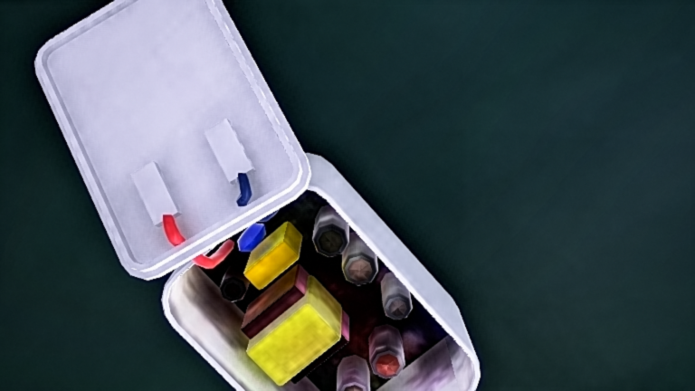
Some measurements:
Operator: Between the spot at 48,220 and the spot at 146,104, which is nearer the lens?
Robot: the spot at 146,104
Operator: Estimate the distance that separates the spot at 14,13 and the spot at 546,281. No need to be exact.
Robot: ~4 in
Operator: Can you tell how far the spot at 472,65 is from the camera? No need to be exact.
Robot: ~6 in
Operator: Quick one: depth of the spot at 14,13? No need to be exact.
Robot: ~6 in
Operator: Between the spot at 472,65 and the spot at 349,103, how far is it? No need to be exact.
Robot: ~1 in
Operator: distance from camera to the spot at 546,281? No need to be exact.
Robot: ~6 in
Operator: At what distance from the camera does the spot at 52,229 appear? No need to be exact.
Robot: ~6 in
